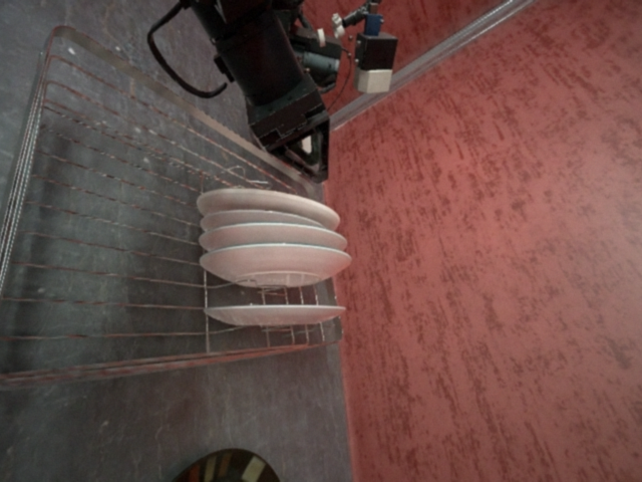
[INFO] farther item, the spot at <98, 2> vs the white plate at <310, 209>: the spot at <98, 2>
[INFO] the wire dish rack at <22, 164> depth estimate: 24.3 cm
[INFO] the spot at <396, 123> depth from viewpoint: 87.2 cm
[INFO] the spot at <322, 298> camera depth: 68.3 cm
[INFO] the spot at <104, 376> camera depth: 21.0 cm
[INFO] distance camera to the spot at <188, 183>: 48.2 cm
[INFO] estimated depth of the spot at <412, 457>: 52.3 cm
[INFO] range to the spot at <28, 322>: 27.4 cm
